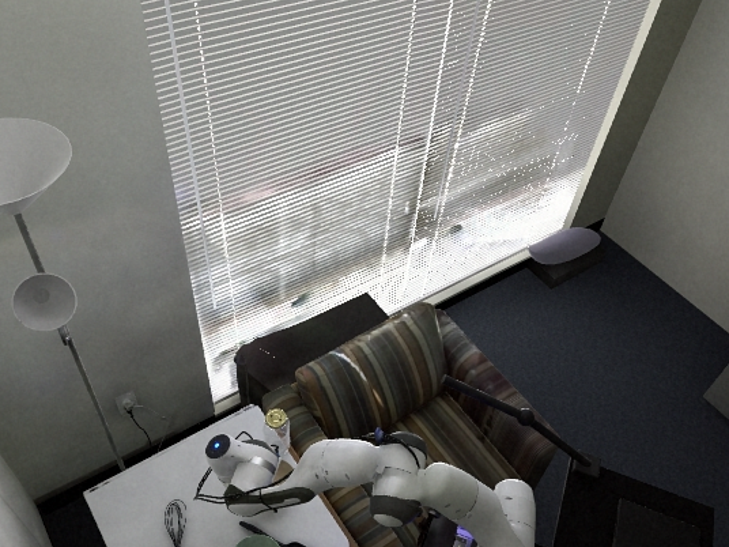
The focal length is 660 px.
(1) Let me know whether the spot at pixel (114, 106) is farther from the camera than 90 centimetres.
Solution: yes
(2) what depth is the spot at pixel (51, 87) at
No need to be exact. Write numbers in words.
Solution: one hundred sixty centimetres
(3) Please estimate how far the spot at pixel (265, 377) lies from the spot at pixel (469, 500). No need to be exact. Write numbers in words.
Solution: one hundred twenty-nine centimetres
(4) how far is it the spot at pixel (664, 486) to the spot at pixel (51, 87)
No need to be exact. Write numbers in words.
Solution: two hundred eighty-four centimetres
